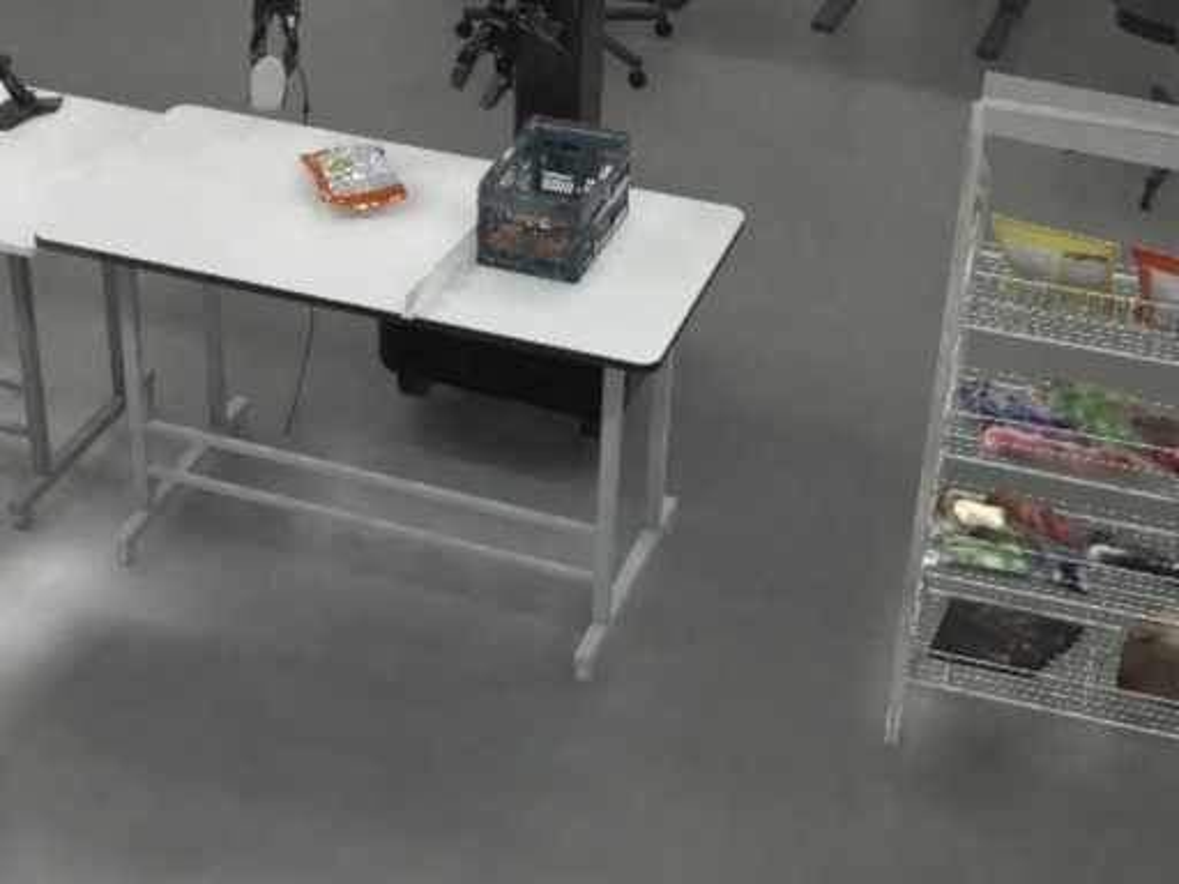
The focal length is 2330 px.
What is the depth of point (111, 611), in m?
4.57
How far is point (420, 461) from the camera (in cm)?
503.2
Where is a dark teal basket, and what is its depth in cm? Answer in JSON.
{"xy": [500, 256], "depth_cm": 425.3}
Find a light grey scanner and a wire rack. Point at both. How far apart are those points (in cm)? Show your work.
Light grey scanner: pixel (263, 88), depth ≈ 441.5 cm
Wire rack: pixel (1083, 109), depth ≈ 350.7 cm
Difference across the image ≈ 137.2 cm
Depth difference = 441.5 − 350.7 = 90.8 cm
Straight-line distance = √(difference across the image² + depth difference²) = √(137.2² + 90.8²) = 164.5 cm
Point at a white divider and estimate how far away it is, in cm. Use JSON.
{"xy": [459, 254], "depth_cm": 422.7}
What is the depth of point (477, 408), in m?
5.21
